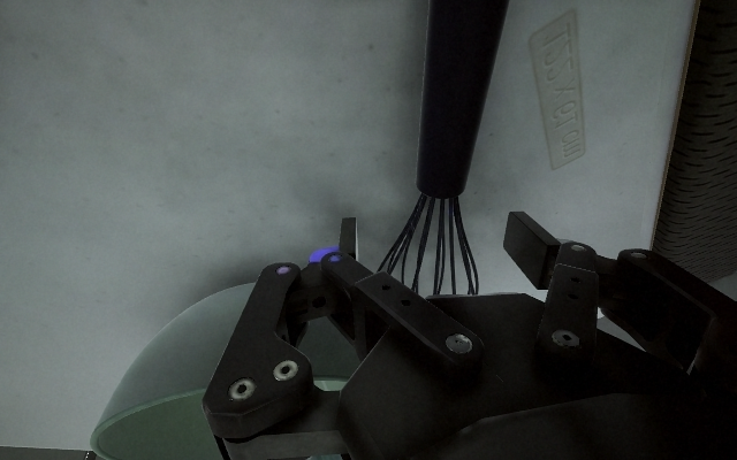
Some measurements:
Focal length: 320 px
Prompt: Who's closer to the camera, point column 202, row 138 or point column 716, row 29?
Response: point column 202, row 138

Prompt: How far away from the viewer does the black whisk near column 465, row 28 sit? In centimeters, please. Digits only.
Response: 8.7

Prompt: How far from the camera would you say point column 378, row 408 is? In centimeters, please. Digits only.
Response: 6.7

Prompt: Tell me if point column 229, row 248 is farther away than point column 373, row 301.
Response: yes

Prompt: point column 675, row 2 or point column 670, row 309 nearer to camera
Response: point column 670, row 309

